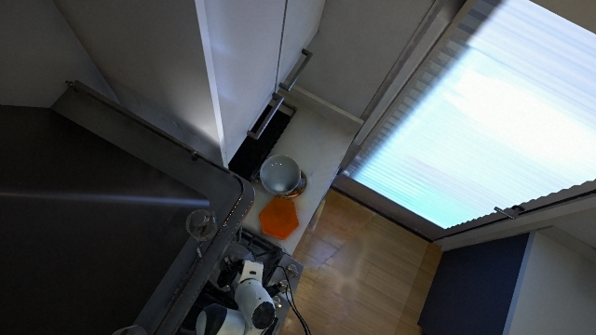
how much further is the orange trivet @ (279, 214) than the glass container @ (207, 226) from the cam
(in meters) Just the number.
0.91
Along the viewing direction, how far away is the bowl @ (275, 178)? (in meters) Just the number.
1.59
How far away does the spot at (432, 316) sit from the point where this was shot? (in meters) Just the number.
2.22
What's the distance to the cabinet door @ (304, 15) from the camera position? (in meters) Just the number.
1.02
Need to know the nearer one: the spot at (272, 17) or the spot at (455, 278).
spot at (272, 17)
Which is more close to camera, the spot at (106, 188) or the spot at (451, 257)?
spot at (106, 188)
